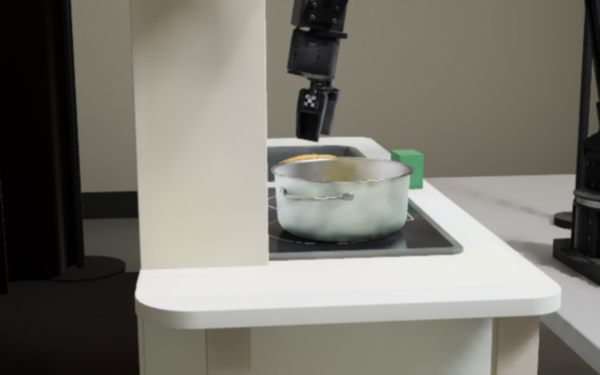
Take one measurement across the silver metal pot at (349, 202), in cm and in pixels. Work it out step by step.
Real span ~ 10.8 cm
Opposite edges: (276, 199), (407, 199)
Apparent span = 407 - 276 = 131 px
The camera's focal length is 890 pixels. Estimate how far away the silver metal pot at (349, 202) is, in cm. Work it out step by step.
Depth = focal length * real span / apparent span = 890 * 10.8 / 131 = 73.4 cm
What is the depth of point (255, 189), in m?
0.66
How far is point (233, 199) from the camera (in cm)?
65.5
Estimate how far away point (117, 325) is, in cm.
214.3
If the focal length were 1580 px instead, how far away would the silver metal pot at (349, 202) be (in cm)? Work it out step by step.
Depth = focal length * real span / apparent span = 1580 * 10.8 / 131 = 130.3 cm
